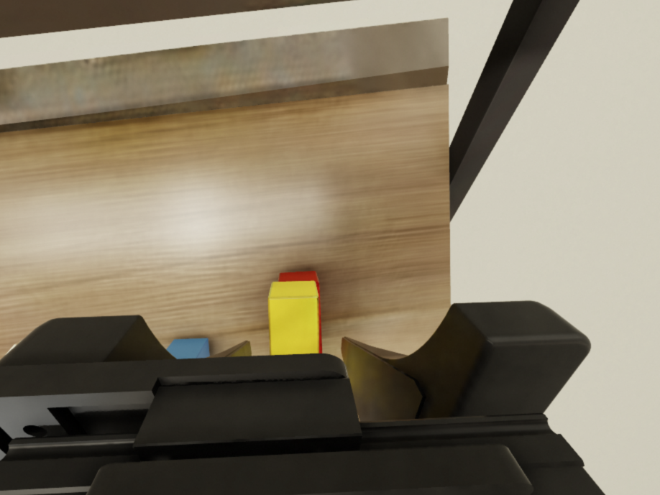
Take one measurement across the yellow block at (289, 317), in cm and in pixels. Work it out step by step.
Physical size ~ 3.1 cm
Edge pixels: (268, 317), (319, 317)
Apparent size = 319 - 268 = 51 px
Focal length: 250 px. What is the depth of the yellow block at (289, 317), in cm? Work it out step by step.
Depth = focal length * physical size / apparent size = 250 * 3.1 / 51 = 15.2 cm
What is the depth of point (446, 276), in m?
0.212
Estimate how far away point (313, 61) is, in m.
0.184
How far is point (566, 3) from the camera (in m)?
0.120
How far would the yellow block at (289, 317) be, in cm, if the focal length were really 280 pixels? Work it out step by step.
Depth = focal length * physical size / apparent size = 280 * 3.1 / 51 = 17.0 cm
